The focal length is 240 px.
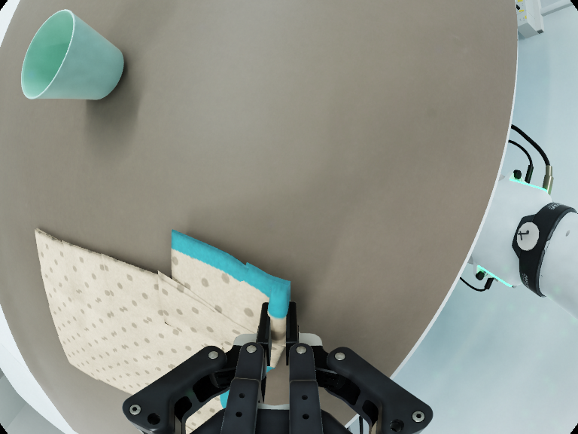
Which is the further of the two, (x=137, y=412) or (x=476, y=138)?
(x=476, y=138)

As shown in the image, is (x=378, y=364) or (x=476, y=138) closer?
(x=476, y=138)

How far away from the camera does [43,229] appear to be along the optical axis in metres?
0.214

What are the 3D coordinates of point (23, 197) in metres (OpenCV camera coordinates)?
(-0.385, -0.028, 0.203)

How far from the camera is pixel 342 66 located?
0.574 feet

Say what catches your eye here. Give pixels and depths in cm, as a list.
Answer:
- green cup (64, 66): 9.6 cm

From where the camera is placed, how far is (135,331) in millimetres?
241

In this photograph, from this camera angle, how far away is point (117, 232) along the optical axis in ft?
0.699

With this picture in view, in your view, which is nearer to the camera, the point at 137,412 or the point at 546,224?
the point at 137,412

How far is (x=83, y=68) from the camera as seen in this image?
116 millimetres

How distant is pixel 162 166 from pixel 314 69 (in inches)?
6.13

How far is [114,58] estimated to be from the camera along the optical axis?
5.84 inches

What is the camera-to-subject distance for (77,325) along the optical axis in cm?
24.2

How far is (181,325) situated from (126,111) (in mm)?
224

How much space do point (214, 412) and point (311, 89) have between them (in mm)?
428

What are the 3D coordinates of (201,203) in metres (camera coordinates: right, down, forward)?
(-0.077, -0.012, 0.205)

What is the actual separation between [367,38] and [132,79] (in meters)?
0.220

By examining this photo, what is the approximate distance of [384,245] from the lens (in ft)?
0.703
